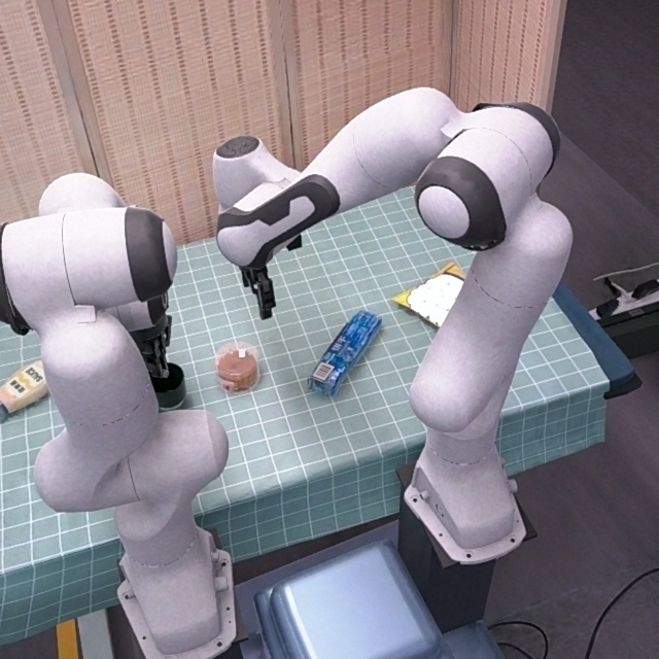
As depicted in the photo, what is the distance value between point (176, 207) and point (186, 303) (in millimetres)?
330

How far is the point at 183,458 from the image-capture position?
3.577 feet

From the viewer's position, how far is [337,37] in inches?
76.47

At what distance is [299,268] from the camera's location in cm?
187.6

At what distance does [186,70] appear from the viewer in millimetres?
1808

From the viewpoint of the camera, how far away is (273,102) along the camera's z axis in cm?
195.9

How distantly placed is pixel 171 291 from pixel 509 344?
0.939 m

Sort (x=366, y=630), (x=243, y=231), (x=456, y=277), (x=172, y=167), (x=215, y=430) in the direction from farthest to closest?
(x=172, y=167) → (x=456, y=277) → (x=366, y=630) → (x=243, y=231) → (x=215, y=430)

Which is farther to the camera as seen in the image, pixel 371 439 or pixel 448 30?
pixel 448 30

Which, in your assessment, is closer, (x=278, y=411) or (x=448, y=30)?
(x=278, y=411)

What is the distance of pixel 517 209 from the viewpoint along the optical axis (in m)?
0.972

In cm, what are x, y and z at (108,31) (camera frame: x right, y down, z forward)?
(-44.0, -59.4, 167.7)

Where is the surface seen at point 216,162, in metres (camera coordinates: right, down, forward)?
(-0.171, -0.254, 1.280)

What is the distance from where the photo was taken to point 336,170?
42.66 inches

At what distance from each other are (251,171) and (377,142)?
30.2 cm

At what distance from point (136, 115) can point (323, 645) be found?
1.164 meters

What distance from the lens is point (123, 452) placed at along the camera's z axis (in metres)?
1.003
